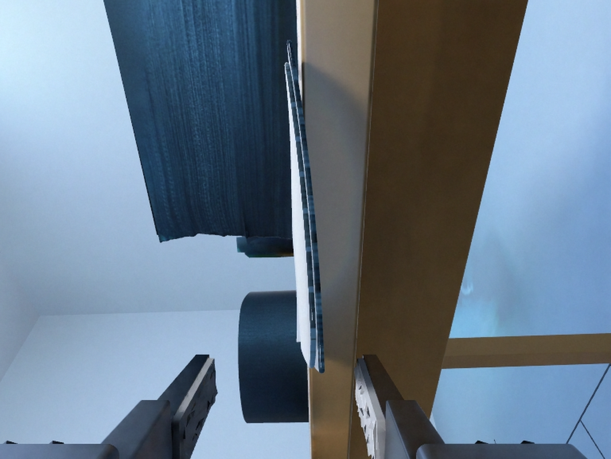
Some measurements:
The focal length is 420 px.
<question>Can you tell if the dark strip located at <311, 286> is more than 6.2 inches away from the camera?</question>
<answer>no</answer>
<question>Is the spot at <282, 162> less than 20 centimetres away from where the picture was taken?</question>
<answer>no</answer>
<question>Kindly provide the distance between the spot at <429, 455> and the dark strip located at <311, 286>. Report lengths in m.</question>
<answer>0.052 metres</answer>
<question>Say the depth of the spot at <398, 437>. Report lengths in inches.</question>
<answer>3.4 inches</answer>
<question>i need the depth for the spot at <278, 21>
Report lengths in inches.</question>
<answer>16.3 inches</answer>
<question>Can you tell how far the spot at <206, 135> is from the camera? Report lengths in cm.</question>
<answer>47.3 centimetres</answer>
